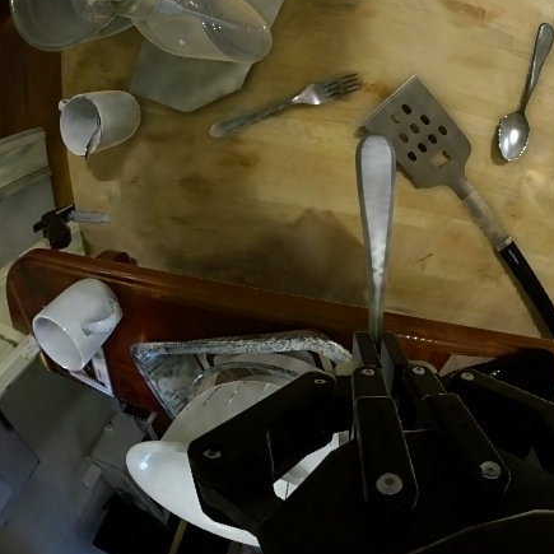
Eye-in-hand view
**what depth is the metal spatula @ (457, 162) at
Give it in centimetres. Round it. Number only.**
38

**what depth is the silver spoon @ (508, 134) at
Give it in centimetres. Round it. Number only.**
34

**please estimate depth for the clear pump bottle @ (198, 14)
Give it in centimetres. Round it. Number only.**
21

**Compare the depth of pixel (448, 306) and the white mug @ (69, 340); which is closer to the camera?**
white mug @ (69, 340)

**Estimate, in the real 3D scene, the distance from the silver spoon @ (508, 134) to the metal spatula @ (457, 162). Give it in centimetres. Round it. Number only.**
8

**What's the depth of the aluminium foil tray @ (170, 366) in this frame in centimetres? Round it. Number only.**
41

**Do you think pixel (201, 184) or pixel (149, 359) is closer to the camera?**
pixel (149, 359)

